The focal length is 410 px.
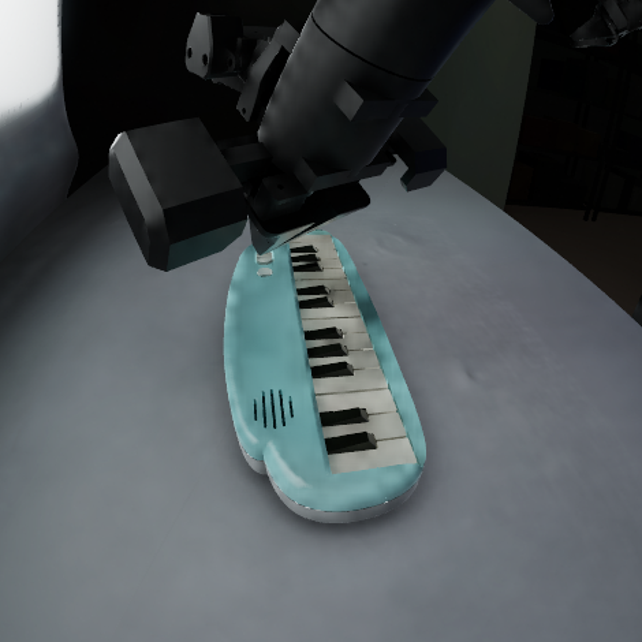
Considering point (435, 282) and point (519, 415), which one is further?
point (435, 282)

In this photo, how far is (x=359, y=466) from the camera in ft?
0.502

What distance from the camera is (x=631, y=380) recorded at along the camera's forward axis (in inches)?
8.54

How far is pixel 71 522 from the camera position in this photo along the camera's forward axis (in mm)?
144

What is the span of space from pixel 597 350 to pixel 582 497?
0.134 m

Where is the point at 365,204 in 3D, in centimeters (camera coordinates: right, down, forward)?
(2.4, -6.5, 21.8)

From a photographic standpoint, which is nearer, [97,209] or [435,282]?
[435,282]

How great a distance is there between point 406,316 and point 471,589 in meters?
0.185

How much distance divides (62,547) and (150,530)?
0.044 m

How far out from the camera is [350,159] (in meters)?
0.163

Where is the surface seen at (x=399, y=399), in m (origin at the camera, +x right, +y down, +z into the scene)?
(0.037, 0.037, 0.187)

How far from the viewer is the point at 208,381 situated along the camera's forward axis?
222 mm

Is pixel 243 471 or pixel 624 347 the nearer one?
pixel 243 471

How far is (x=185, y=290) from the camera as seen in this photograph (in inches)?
11.78

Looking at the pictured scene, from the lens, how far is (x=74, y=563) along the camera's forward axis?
12.9cm

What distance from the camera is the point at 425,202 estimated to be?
1.558 ft

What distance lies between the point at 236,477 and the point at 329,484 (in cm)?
5.2
